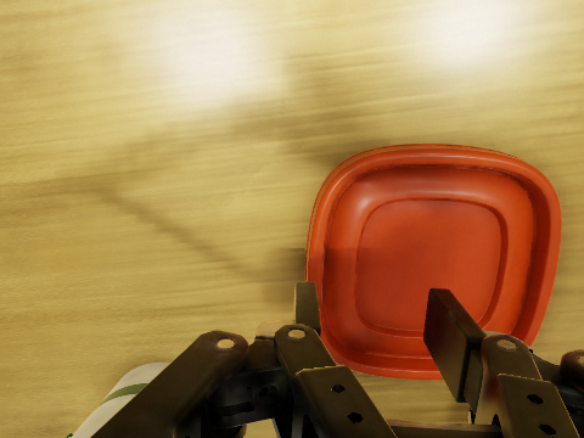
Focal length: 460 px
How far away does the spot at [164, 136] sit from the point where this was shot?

That's 20.6 centimeters.

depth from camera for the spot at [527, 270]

21.7 centimeters.

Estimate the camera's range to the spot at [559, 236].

Looks like 20.4 centimeters.

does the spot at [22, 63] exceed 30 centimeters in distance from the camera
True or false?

False.

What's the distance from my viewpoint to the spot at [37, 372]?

Estimated at 23.9 centimeters.

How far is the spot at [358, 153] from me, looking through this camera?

Depth: 20.5 centimeters.

